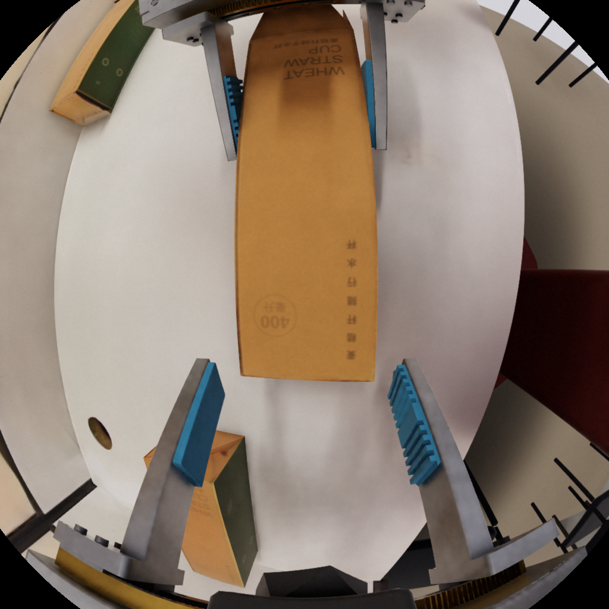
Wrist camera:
> I need to line up with point 300,333. How far sideways?
0.1 inches to the left
> how far is point 327,260 away from the gripper tips
roughly 2.1 inches
> to point at point 376,286 how must the gripper move in left right and up down
1.2 inches to the right; 1.3 inches up
